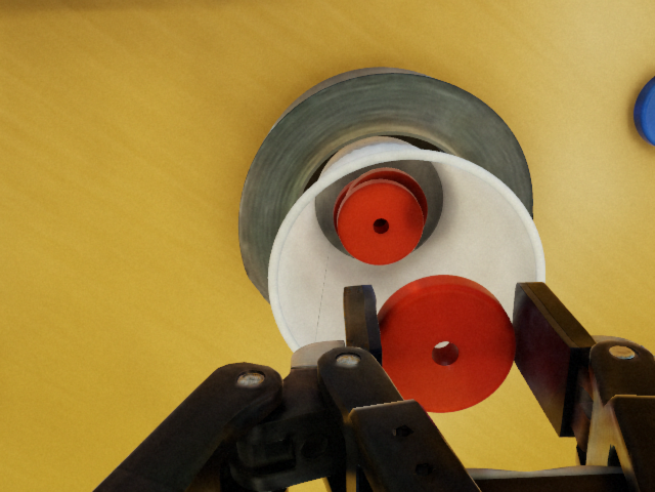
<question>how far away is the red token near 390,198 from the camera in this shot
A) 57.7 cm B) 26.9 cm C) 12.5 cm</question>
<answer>B)</answer>
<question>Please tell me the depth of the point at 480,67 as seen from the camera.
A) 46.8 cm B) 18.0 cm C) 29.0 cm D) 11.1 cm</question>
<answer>C)</answer>
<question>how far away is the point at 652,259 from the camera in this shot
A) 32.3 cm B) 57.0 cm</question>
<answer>A)</answer>
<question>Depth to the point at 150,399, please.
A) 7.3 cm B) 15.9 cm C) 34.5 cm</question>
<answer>C)</answer>
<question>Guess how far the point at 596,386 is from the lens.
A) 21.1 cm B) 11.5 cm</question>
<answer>B)</answer>
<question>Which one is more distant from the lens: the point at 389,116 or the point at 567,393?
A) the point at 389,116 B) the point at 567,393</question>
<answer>A)</answer>
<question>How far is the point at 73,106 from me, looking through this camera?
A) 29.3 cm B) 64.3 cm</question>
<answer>A)</answer>
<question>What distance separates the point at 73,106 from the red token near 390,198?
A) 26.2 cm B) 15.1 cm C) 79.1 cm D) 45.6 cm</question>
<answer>B)</answer>
